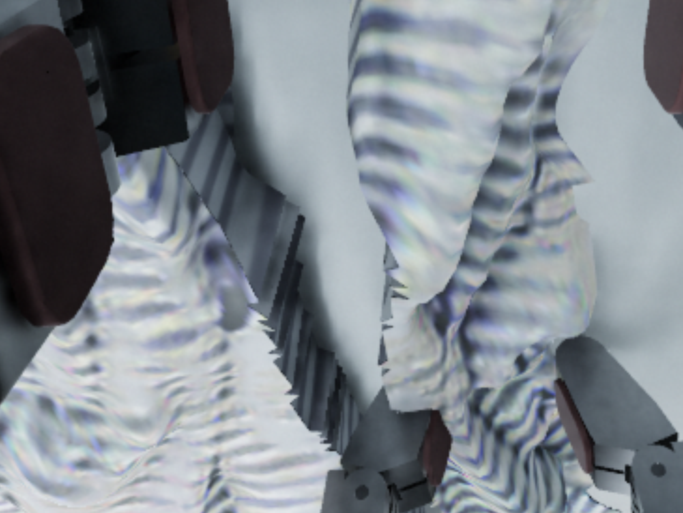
Is pixel 309,75 in front of pixel 523,293, as seen from the camera? Write 1 for yes and 0 for no.
Answer:
1
Which is the more faraway one, pixel 30,506 or pixel 551,291?
Answer:
pixel 30,506
From the camera's viewpoint, is pixel 227,184 closer in than pixel 644,345? Write 1 for yes and 0 for no.
Answer:
1
Let me know the depth of pixel 352,386. I need it in millimeters.
Answer:
approx. 331 millimeters
Measure the straight-line distance from pixel 352,386 to pixel 644,345. I need it in millimeters.
Answer:
approx. 137 millimeters
What is the Euclidean distance between pixel 30,506 and pixel 227,184? I need it in millimeters.
Answer:
approx. 175 millimeters
